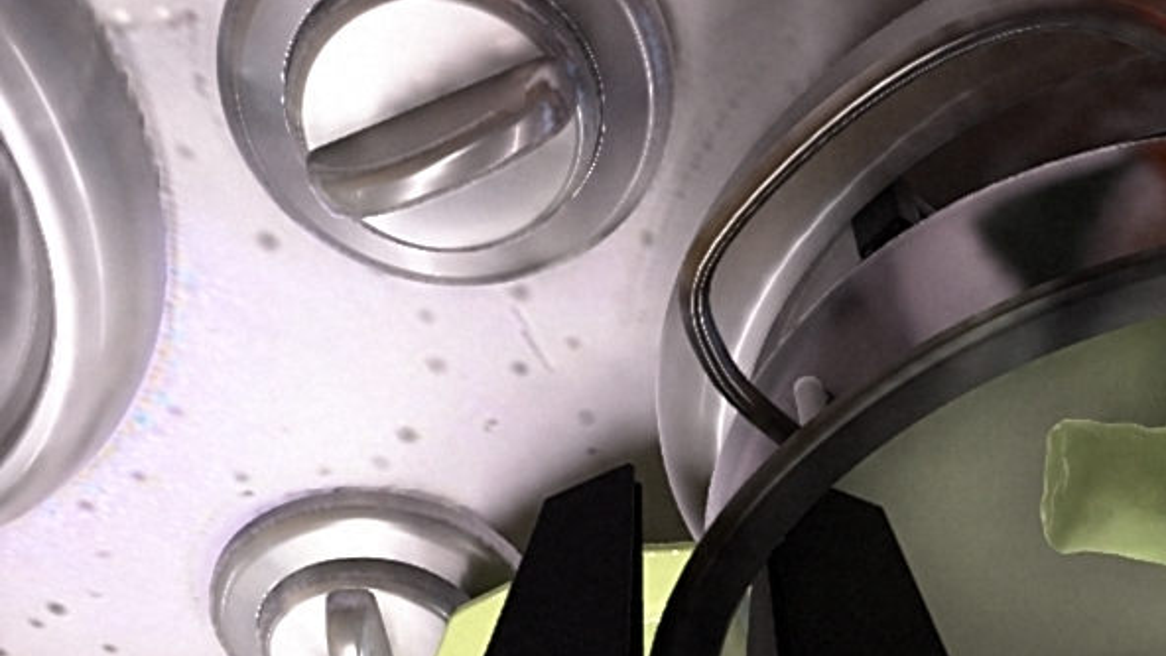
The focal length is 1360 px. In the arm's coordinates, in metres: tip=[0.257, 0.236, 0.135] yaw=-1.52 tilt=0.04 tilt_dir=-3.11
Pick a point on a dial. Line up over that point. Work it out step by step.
Dial: at (387, 609)
Going straight down, the gripper lands at: (677, 227)
Error right in the picture ~ -0.042 m
Error up in the picture ~ -0.059 m
Picture right, in the arm's axes = (cos(yaw), sin(yaw)) = (cos(-1.52), sin(-1.52)) = (0.051, -0.999)
Picture up, in the arm's axes = (-sin(yaw), cos(yaw)) = (0.999, 0.051)
Move = error right * picture right + error up * picture up = -0.042 * (0.051, -0.999) + (-0.059) * (0.999, 0.051) = (-0.061, 0.039) m
New position = tip + move = (0.257, 0.236) + (-0.061, 0.039) = (0.196, 0.275) m
Length of the move = sqrt((-0.061)**2 + 0.039**2) = 0.072 m
Lined up before the move (within 0.02 m)? 0.072 >= 0.02, so no
